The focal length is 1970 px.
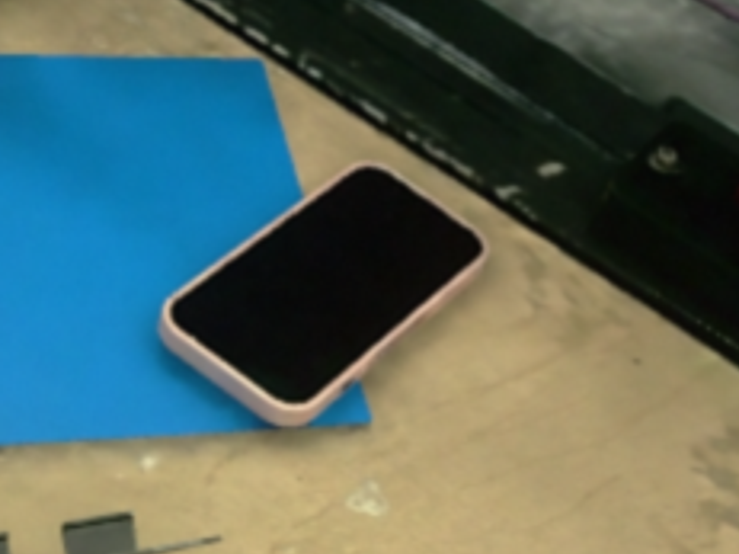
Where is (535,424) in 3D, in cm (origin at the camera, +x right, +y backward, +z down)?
(6.9, -81.1, 6.1)

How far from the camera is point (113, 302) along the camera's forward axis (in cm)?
80.7

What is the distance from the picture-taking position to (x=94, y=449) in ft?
2.48

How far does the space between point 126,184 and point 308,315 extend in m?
0.11

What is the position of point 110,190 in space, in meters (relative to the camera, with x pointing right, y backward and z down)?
(-0.110, -0.852, -0.037)

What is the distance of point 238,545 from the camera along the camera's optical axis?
73.7 centimetres

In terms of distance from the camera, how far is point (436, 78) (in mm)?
949

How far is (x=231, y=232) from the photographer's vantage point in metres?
0.85

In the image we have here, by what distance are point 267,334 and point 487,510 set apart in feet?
0.37

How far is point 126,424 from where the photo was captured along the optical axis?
0.76m

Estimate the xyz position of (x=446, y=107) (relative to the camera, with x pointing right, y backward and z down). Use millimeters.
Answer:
(36, -935, -80)

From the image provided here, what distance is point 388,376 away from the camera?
2.667 ft

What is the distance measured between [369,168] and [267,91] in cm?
7.3

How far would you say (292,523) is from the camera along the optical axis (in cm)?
75.0

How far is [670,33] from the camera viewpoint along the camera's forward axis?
3.314 ft
